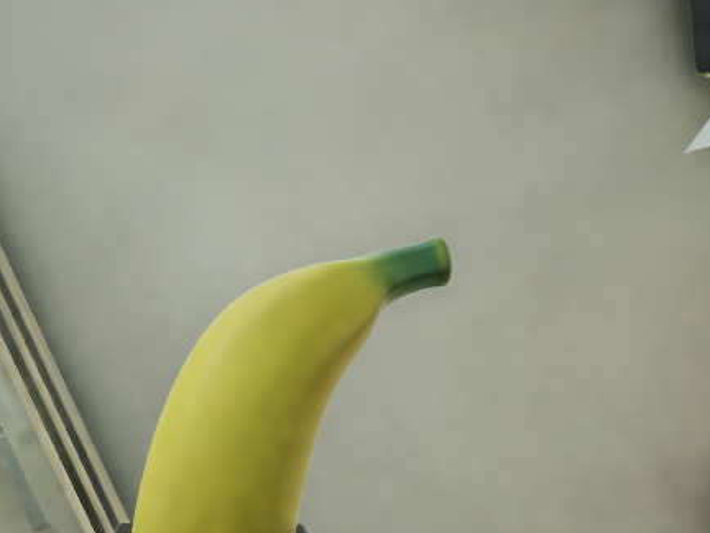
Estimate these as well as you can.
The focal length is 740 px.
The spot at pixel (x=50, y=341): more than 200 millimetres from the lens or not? Yes.
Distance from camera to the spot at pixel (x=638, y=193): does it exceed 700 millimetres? No.
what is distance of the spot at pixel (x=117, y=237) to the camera Close to 254 millimetres.
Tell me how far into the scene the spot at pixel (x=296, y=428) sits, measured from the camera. Approximately 155 millimetres.
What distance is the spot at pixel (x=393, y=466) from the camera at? I'd estimate 270 millimetres.
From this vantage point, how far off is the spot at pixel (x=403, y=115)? Looks like 273 millimetres.
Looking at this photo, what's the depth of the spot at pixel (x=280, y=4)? Roughly 266 millimetres.
